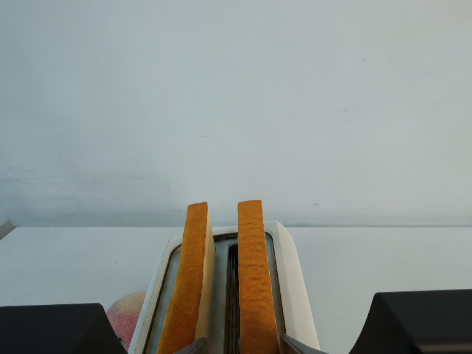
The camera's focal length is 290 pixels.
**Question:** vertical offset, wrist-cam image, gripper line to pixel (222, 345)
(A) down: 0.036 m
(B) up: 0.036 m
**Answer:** (A)

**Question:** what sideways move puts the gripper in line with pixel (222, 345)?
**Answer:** left: 0.012 m

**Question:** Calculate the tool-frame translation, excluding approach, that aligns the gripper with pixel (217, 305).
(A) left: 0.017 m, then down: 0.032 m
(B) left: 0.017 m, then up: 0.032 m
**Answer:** (A)

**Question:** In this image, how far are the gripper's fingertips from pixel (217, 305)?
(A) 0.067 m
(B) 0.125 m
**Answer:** (A)

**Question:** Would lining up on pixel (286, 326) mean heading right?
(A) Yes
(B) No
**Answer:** (A)

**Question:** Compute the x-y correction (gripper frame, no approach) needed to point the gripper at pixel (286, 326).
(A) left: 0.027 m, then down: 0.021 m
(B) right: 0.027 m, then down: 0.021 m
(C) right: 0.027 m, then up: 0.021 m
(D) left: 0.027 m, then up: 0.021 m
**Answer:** (B)

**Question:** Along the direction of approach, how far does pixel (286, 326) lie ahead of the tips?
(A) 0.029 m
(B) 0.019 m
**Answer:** (A)

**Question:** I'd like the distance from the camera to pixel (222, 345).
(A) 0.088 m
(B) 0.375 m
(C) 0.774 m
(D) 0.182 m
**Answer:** (D)

